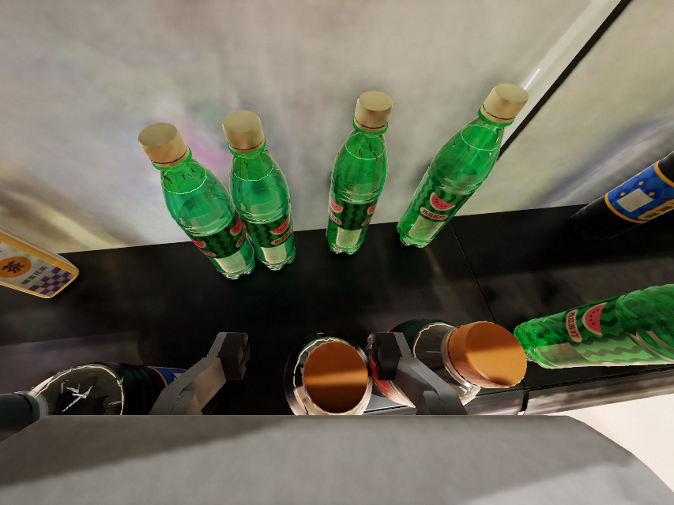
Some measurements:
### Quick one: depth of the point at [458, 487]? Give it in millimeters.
70 mm.

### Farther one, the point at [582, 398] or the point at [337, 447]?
The point at [582, 398].

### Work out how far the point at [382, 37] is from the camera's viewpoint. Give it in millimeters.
196 mm.

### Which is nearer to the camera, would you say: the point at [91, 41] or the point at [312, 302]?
The point at [91, 41].

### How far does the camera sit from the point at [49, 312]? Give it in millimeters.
312 mm.

